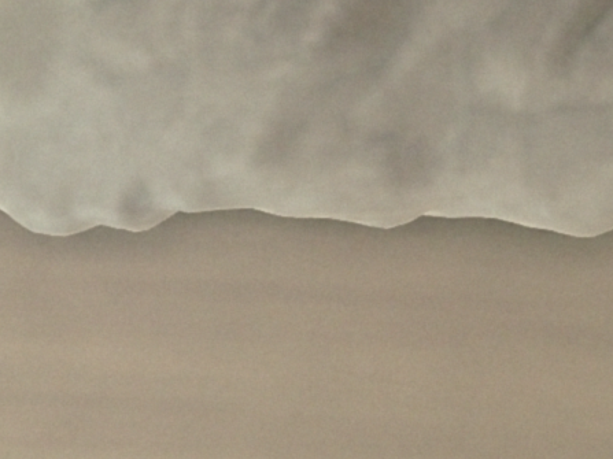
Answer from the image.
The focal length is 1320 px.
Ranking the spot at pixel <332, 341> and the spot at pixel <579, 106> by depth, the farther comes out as the spot at pixel <332, 341>.
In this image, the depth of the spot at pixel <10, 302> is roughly 195mm.
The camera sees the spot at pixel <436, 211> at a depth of 164mm.
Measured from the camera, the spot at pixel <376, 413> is 213mm away.
